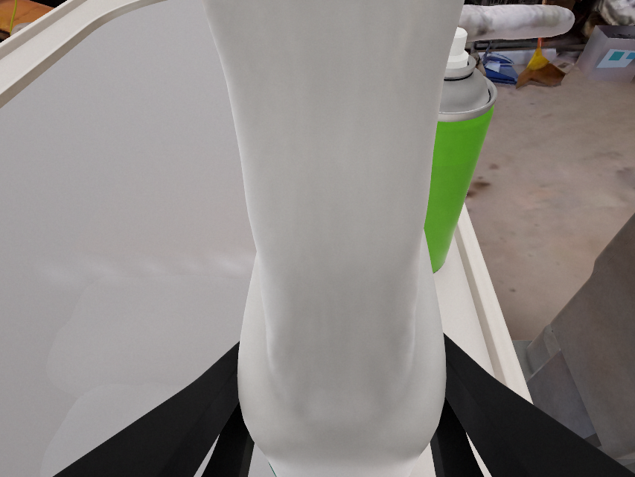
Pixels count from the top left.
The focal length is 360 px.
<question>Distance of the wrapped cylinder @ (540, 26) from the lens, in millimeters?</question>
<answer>Maybe 781 millimetres.</answer>
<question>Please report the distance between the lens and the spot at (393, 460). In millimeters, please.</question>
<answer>Maybe 69 millimetres.</answer>
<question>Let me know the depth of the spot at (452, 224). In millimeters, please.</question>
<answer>I'd say 269 millimetres.</answer>
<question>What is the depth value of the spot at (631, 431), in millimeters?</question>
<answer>Close to 336 millimetres.</answer>
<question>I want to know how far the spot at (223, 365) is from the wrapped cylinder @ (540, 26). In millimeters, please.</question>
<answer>About 1003 millimetres, straight-line.</answer>
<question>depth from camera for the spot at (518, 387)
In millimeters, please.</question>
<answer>I'd estimate 232 millimetres.</answer>
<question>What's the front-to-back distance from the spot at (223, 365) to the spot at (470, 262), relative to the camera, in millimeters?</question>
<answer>About 214 millimetres.</answer>
